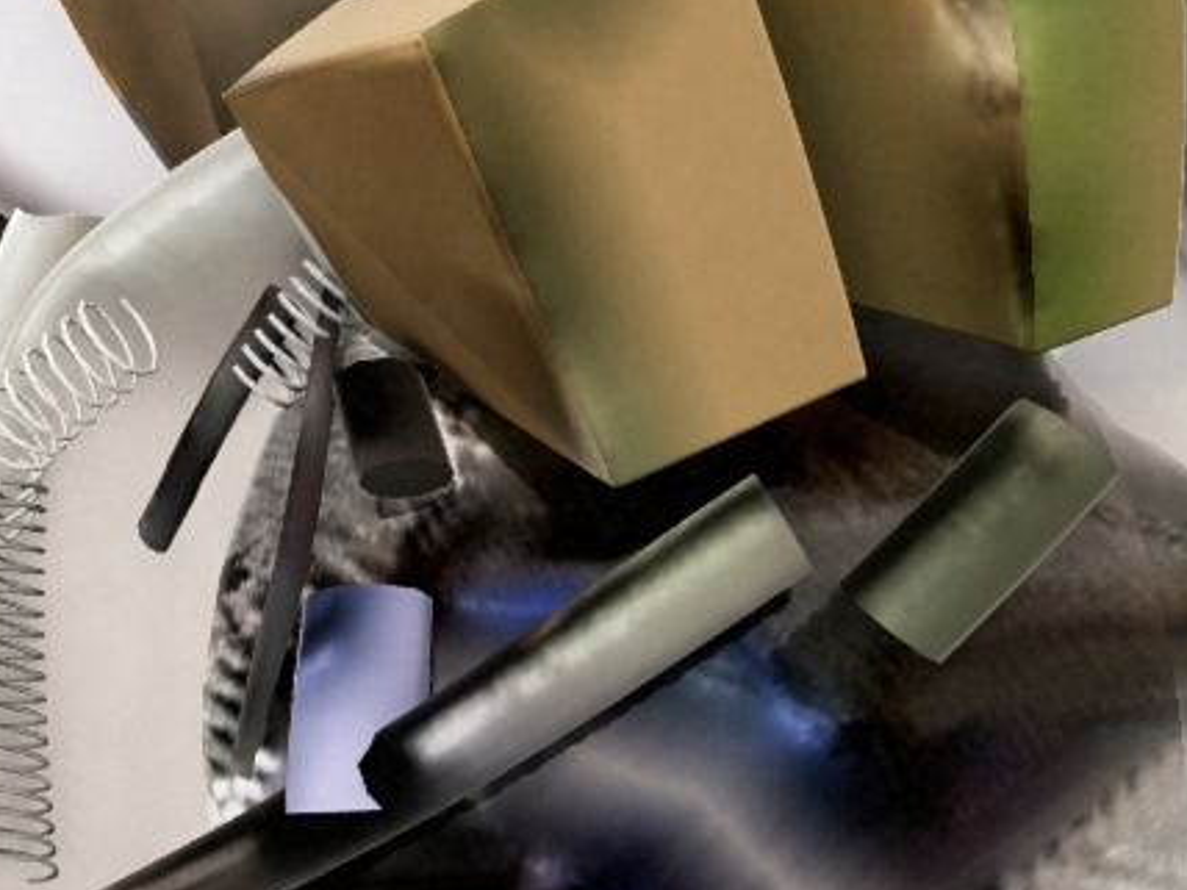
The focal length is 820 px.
**how long the short black cylinder located at (384, 408) is?**
2.3 cm

**What's nearer the camera in this picture, the small cardboard box located at (766, 140) or the short black cylinder located at (384, 408)?**
the small cardboard box

